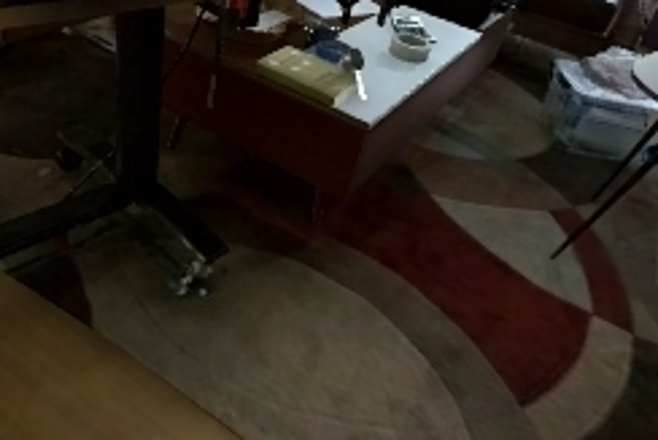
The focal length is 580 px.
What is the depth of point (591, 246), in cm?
174.7
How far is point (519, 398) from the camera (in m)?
1.252
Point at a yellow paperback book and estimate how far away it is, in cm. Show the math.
Position in the image: (327, 82)
Edge pixels: (267, 56), (352, 94)
Size in the image = sqrt((352 - 267)^2 + (94 - 56)^2) = 93 px
Real size ≈ 21.8 cm
Distance = focal length * real size / size in the image = 580 * 21.8 / 93 = 136.0 cm
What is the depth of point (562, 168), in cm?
210.6
